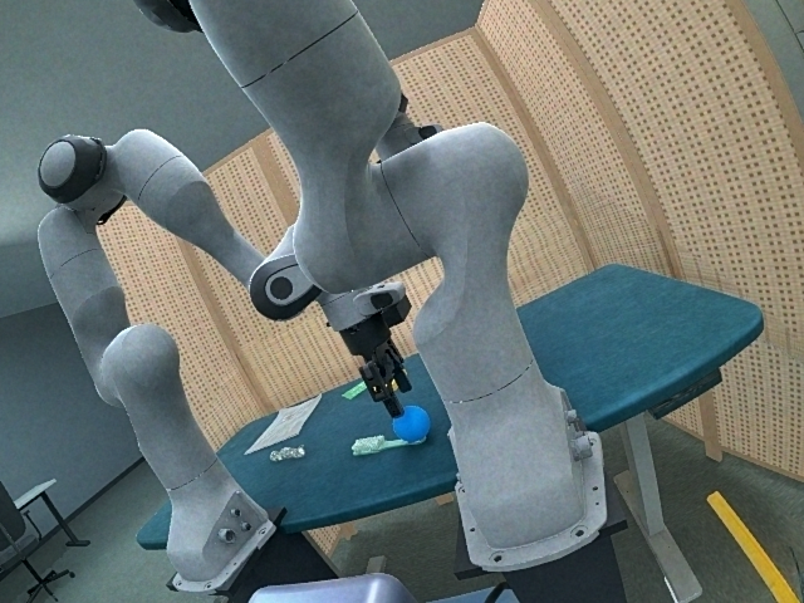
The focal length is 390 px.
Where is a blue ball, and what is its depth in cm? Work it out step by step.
Position in the image: (417, 427)
Opposite edges: (398, 437), (424, 411)
Size in pixels = √((424 − 398)² + (437 − 411)²) = 37 px
True size ≈ 6.1 cm
Distance = focal length × true size ÷ size in pixels = 390 × 6.1 ÷ 37 = 64.3 cm
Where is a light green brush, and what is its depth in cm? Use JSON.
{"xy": [371, 442], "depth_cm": 68.5}
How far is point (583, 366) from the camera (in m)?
0.606
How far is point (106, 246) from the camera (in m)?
1.051
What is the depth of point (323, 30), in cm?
21.2
